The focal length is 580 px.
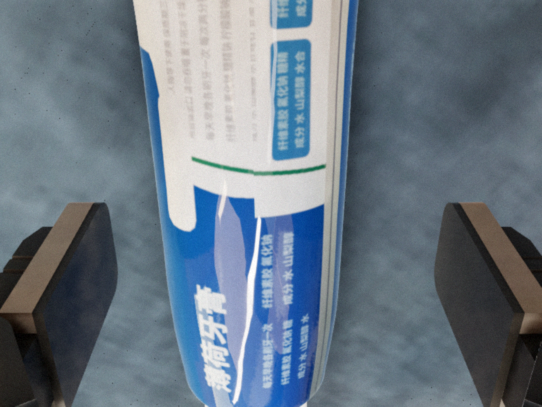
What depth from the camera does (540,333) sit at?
8.9 centimetres

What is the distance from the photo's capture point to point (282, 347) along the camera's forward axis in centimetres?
12.8

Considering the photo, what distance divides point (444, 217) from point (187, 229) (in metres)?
0.053

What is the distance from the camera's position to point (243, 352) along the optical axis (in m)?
0.127

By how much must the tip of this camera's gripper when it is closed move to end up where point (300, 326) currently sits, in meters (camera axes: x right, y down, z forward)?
(0.005, 0.020, 0.003)

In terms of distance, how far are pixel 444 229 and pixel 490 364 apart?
0.032 meters

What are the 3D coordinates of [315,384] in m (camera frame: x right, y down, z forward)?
(0.011, 0.044, 0.142)

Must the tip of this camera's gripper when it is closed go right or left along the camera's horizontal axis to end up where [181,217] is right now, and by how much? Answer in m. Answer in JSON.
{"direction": "left", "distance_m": 0.020}

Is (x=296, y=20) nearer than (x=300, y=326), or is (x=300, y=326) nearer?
(x=296, y=20)

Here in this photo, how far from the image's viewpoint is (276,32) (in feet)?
0.344

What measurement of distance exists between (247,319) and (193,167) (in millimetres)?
35

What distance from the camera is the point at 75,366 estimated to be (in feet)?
0.332

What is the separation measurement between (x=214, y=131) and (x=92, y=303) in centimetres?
4.0

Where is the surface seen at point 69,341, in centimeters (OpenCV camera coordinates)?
(-3.4, 2.3, 9.8)

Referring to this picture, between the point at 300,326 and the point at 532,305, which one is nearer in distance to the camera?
the point at 532,305

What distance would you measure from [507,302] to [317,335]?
0.053m

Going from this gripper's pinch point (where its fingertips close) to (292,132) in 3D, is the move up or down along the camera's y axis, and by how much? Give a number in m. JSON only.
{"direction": "up", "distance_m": 0.021}

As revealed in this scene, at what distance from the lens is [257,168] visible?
112 millimetres

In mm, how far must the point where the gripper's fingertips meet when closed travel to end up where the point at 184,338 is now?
33

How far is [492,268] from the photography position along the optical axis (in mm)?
96

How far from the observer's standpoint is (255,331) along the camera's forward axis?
0.125 m

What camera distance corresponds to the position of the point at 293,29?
106 mm

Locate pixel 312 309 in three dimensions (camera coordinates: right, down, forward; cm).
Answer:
(0.9, 2.3, 12.9)

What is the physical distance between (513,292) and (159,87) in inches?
2.88
